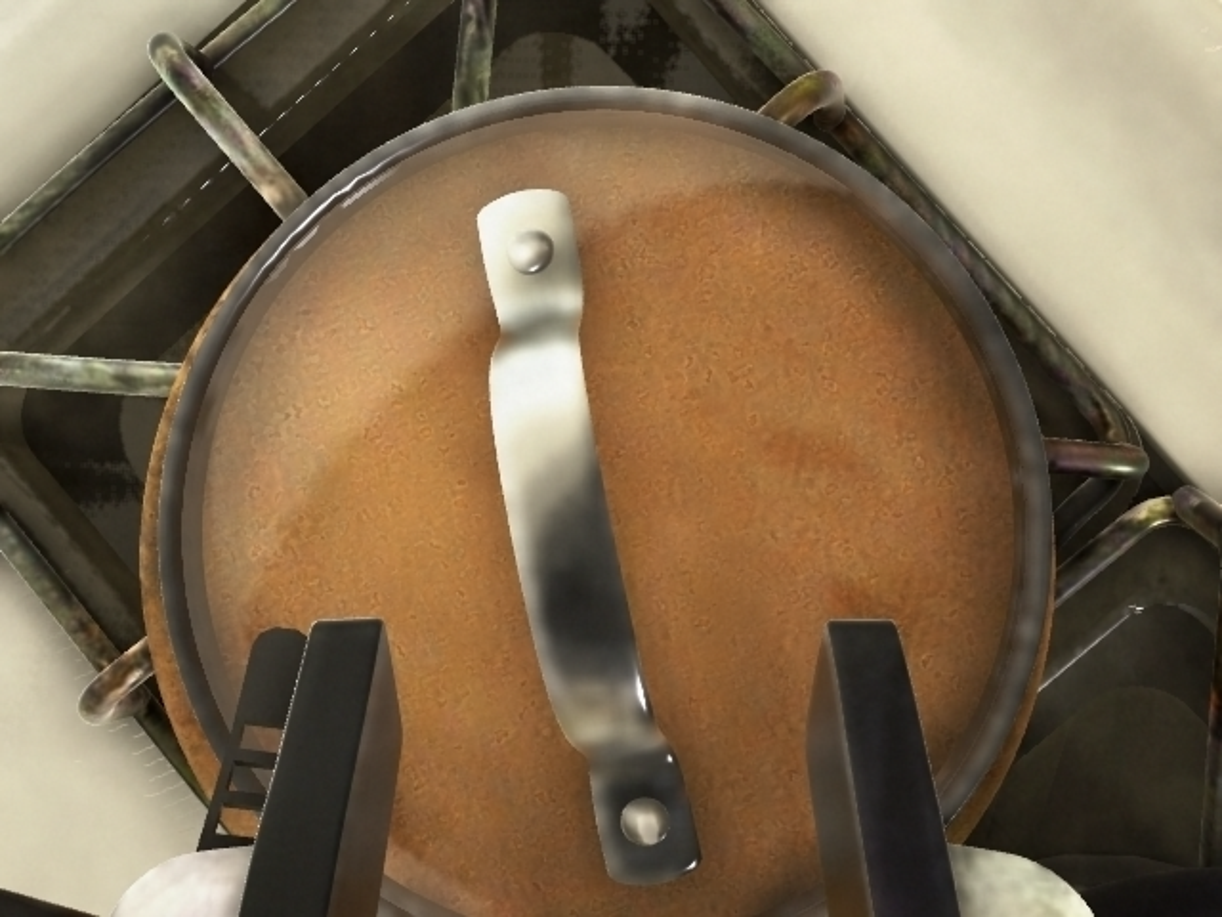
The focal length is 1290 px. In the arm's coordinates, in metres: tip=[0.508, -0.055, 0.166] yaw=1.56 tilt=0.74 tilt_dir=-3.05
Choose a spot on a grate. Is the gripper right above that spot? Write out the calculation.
Grate: at (1123, 532)
Spot straight below the gripper: (655, 587)
Error right in the image ~ 0.099 m
Error up in the image ~ 0.007 m
Image right, in the arm's axes = (cos(yaw), sin(yaw)) = (cos(1.56), sin(1.56)) = (0.011, 1.000)
Image up, in the arm's axes = (-sin(yaw), cos(yaw)) = (-1.000, 0.011)
Move = error right * image right + error up * image up = 0.099 * (0.011, 1.000) + 0.007 * (-1.000, 0.011) = (-0.006, 0.099) m
Goal = tip + move = (0.508, -0.055) + (-0.006, 0.099) = (0.502, 0.044) m
Distance to move = sqrt((-0.006)**2 + 0.099**2) = 0.099 m
Lined up (within 0.02 m)? 0.099 >= 0.02, so no
